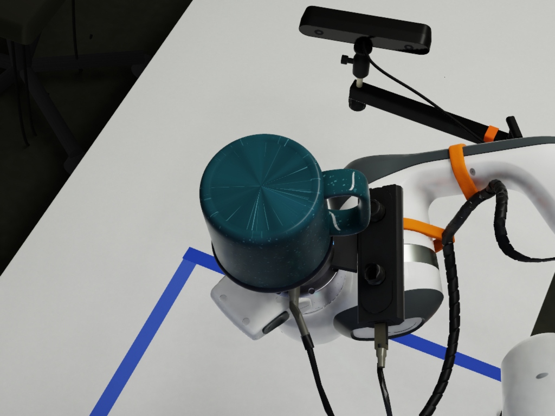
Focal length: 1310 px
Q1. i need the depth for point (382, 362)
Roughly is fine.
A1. about 1.2 m

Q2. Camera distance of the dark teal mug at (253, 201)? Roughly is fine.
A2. about 1.0 m

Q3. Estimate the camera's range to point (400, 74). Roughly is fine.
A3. about 2.2 m

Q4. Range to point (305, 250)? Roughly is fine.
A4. about 1.0 m

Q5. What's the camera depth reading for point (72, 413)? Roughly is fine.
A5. about 1.8 m

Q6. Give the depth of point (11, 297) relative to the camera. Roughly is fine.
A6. about 1.9 m

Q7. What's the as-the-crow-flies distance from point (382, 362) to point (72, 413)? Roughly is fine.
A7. about 0.8 m

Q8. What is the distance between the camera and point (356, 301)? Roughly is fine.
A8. about 1.3 m

